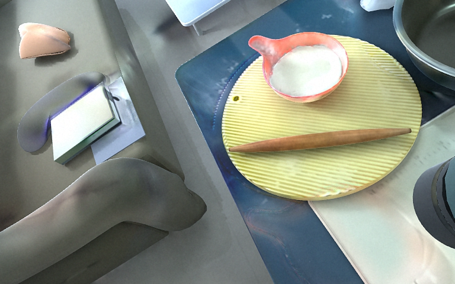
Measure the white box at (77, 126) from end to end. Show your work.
True size ≈ 31.9 cm
Edge pixels: (52, 145), (113, 101)
Size in the image = √((113 - 52)² + (145 - 101)²) = 75 px
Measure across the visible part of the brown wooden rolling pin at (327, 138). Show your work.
True size ≈ 33.7 cm
Edge pixels: (228, 149), (411, 130)
Size in the image = √((411 - 228)² + (149 - 130)²) = 184 px
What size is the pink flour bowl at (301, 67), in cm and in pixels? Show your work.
True size ≈ 17.2 cm
Edge pixels: (262, 70), (348, 64)
Size in the image = √((348 - 262)² + (70 - 64)²) = 86 px
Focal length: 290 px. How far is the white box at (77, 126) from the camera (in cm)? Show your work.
Distance from the camera = focal length × true size / size in the image = 290 × 31.9 / 75 = 123.3 cm
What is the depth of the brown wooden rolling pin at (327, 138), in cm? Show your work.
Distance from the camera = focal length × true size / size in the image = 290 × 33.7 / 184 = 53.1 cm
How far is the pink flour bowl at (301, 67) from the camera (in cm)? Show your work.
Distance from the camera = focal length × true size / size in the image = 290 × 17.2 / 86 = 58.0 cm
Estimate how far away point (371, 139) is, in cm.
52.2
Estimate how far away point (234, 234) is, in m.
1.352
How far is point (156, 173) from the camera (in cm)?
112.6
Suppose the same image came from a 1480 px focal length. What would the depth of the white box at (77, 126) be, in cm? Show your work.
Distance from the camera = focal length × true size / size in the image = 1480 × 31.9 / 75 = 629.5 cm
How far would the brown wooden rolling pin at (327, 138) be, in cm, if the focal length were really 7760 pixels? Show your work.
Distance from the camera = focal length × true size / size in the image = 7760 × 33.7 / 184 = 1421.3 cm
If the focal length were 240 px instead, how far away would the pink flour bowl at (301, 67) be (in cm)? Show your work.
Distance from the camera = focal length × true size / size in the image = 240 × 17.2 / 86 = 48.0 cm
